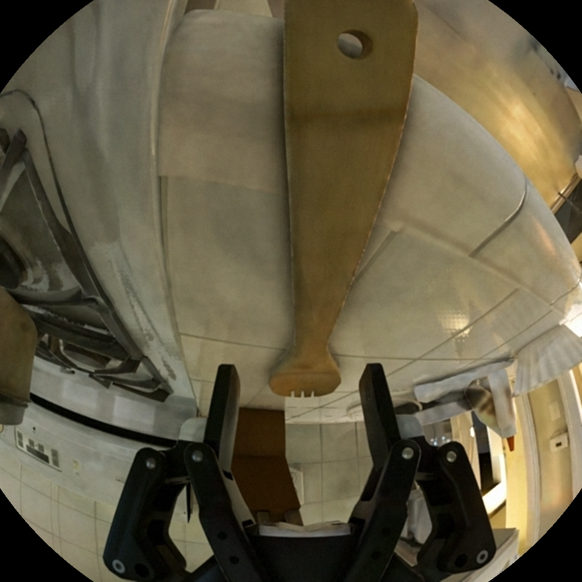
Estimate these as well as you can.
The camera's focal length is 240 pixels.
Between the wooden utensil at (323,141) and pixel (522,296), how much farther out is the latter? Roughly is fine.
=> about 0.07 m
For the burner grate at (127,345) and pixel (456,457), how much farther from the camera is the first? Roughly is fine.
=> about 0.11 m
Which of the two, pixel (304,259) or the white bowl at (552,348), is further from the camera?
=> the white bowl at (552,348)
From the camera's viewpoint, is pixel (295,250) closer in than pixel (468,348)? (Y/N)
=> Y
